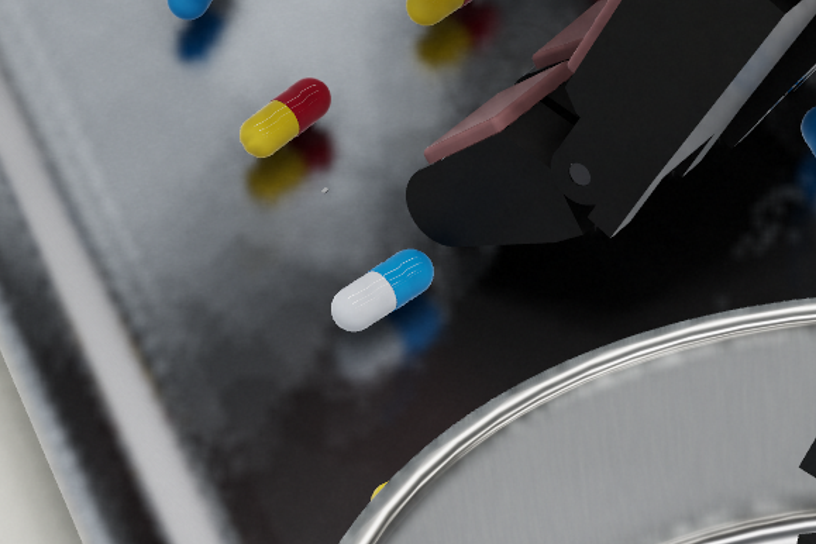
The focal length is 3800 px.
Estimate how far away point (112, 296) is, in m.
0.621
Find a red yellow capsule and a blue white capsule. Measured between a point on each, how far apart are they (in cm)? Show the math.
Red yellow capsule: at (255, 137), depth ≈ 64.4 cm
Blue white capsule: at (386, 298), depth ≈ 60.9 cm
Offset across the image ≈ 3.4 cm
Depth offset = 64.4 - 60.9 = 3.5 cm
Distance = √(offset across the image² + depth offset²) = √(3.4² + 3.5²) = 4.9 cm
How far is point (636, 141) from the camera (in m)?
0.582
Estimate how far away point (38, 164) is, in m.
0.647
